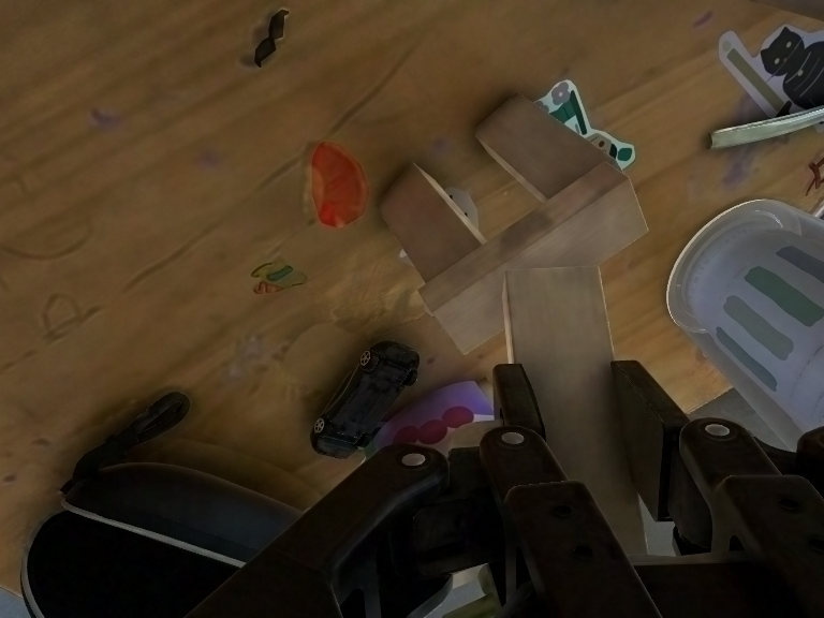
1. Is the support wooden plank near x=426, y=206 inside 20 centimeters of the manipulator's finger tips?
yes
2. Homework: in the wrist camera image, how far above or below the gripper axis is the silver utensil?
6.2 centimeters up
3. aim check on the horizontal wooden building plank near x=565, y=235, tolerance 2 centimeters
no
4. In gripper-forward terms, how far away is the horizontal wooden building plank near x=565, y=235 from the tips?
5.9 centimeters
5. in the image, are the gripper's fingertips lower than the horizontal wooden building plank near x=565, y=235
yes
